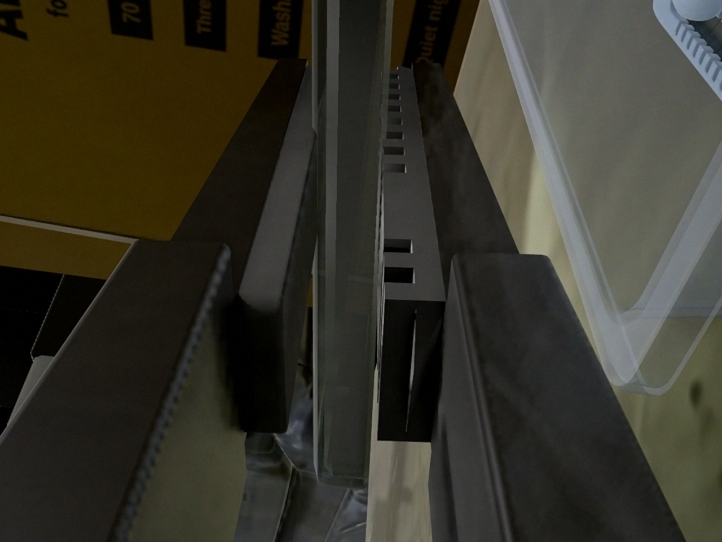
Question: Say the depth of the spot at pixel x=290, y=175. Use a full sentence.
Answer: In camera coordinates, the spot at pixel x=290, y=175 has a depth of 0.062 m.

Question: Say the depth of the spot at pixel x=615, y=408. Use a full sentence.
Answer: In camera coordinates, the spot at pixel x=615, y=408 has a depth of 0.032 m.

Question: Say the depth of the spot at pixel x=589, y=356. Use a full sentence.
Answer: In camera coordinates, the spot at pixel x=589, y=356 has a depth of 0.035 m.

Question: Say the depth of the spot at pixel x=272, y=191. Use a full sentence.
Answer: In camera coordinates, the spot at pixel x=272, y=191 has a depth of 0.060 m.

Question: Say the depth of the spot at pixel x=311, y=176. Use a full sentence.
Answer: In camera coordinates, the spot at pixel x=311, y=176 has a depth of 0.066 m.

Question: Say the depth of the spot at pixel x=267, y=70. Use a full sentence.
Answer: In camera coordinates, the spot at pixel x=267, y=70 has a depth of 0.806 m.

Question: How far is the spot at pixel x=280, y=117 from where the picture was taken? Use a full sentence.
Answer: Along the camera's viewing axis, the spot at pixel x=280, y=117 is 0.074 m out.

